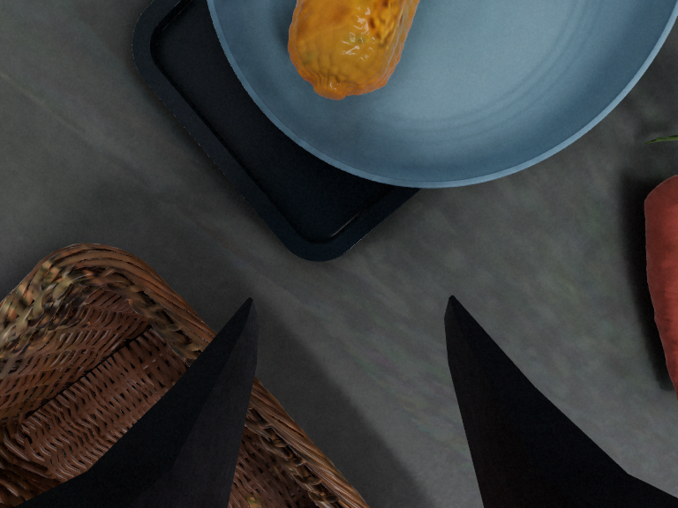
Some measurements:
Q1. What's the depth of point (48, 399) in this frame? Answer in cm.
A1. It's roughly 24.3 cm from the lens.

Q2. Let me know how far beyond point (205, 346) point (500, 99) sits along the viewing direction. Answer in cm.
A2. It's 2.6 cm farther away.

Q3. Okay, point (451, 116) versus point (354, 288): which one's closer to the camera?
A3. Pretty sure it's point (451, 116).

